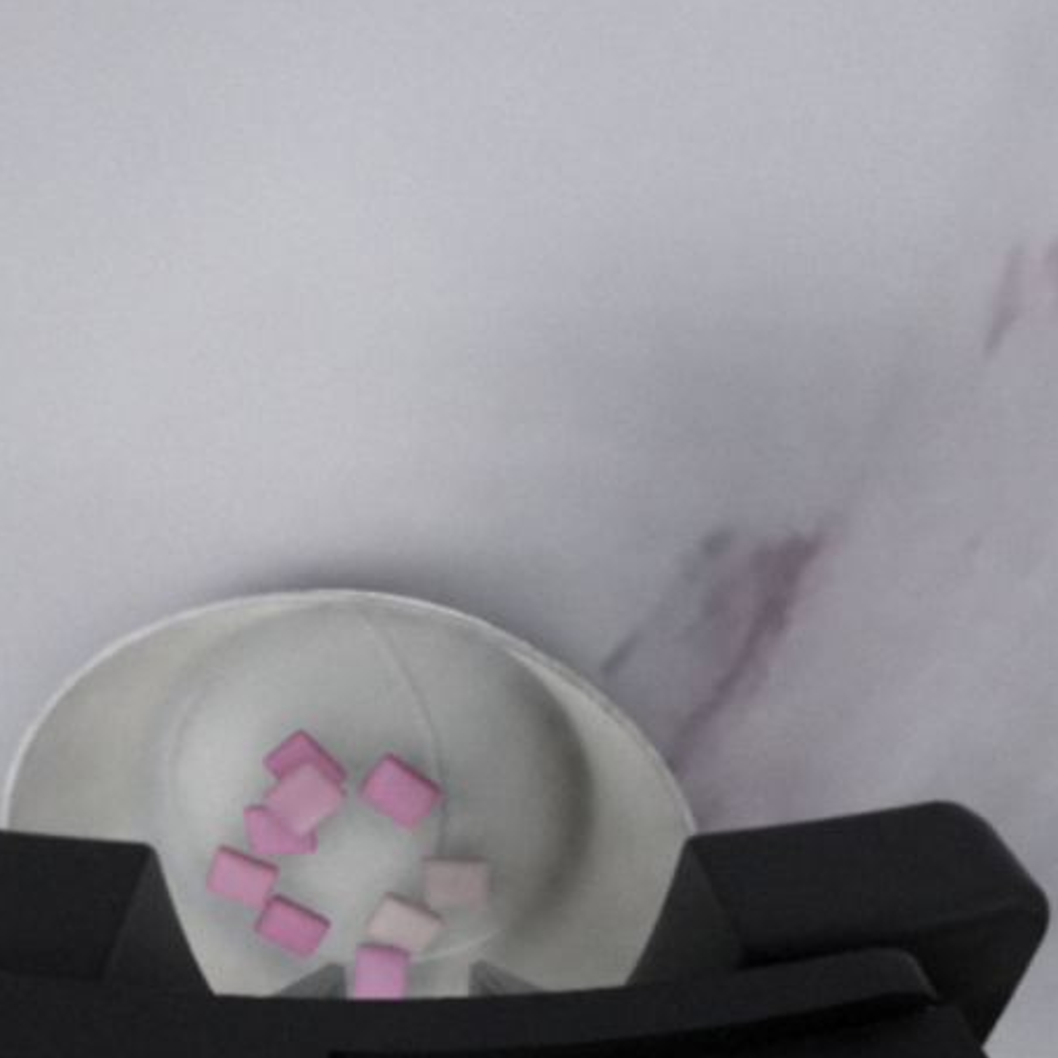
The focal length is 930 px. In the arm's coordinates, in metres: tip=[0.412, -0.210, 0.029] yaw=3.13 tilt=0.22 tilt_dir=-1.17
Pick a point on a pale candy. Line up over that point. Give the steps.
Pale candy: pixel (441, 888)
Going straight down, the gripper lands at: (423, 846)
Offset right in the image ≈ 0.004 m
Offset up in the image ≈ -0.006 m
Image right, in the arm's axes = (cos(yaw), sin(yaw)) = (cos(3.13), sin(3.13)) = (-1.000, 0.012)
Image up, in the arm's axes = (-sin(yaw), cos(yaw)) = (-0.012, -1.000)
Move = offset right * image right + offset up * image up = 0.004 * (-1.000, 0.012) + (-0.006) * (-0.012, -1.000) = (-0.004, 0.006) m
Goal = tip + move = (0.412, -0.210) + (-0.004, 0.006) = (0.408, -0.204) m
Distance to move = sqrt((-0.004)^2 + 0.006^2) = 0.007 m
Lined up to begin with (within 0.02 m)? 0.007 < 0.02, so yes
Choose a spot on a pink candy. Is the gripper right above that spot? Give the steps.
Pink candy: pixel (228, 876)
Going straight down, the gripper lands at: (423, 846)
Offset right in the image ≈ -0.041 m
Offset up in the image ≈ -0.005 m
Image right, in the arm's axes = (cos(yaw), sin(yaw)) = (cos(3.13), sin(3.13)) = (-1.000, 0.012)
Image up, in the arm's axes = (-sin(yaw), cos(yaw)) = (-0.012, -1.000)
Move = offset right * image right + offset up * image up = -0.041 * (-1.000, 0.012) + (-0.005) * (-0.012, -1.000) = (0.041, 0.005) m
Goal = tip + move = (0.412, -0.210) + (0.041, 0.005) = (0.453, -0.205) m
Distance to move = sqrt(0.041^2 + 0.005^2) = 0.041 m
Lined up (within 0.02 m)? 0.041 >= 0.02, so no
